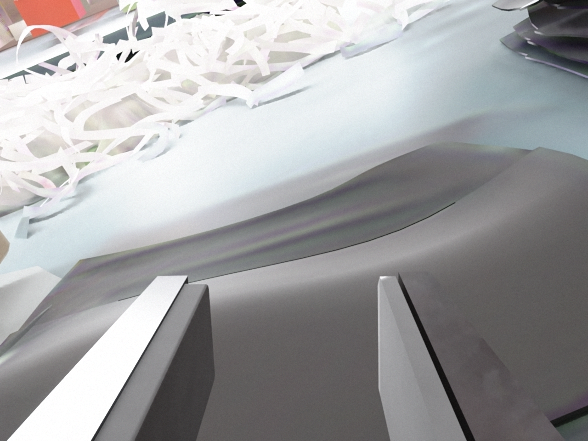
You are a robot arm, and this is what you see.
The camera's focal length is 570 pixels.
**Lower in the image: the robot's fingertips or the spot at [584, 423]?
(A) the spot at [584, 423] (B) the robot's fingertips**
A

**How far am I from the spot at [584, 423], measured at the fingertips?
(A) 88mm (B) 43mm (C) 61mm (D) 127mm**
D

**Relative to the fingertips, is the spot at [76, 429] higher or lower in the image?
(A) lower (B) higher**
A

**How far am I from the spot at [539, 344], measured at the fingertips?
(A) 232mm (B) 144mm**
B

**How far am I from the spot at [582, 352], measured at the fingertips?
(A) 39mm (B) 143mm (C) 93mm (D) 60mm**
B

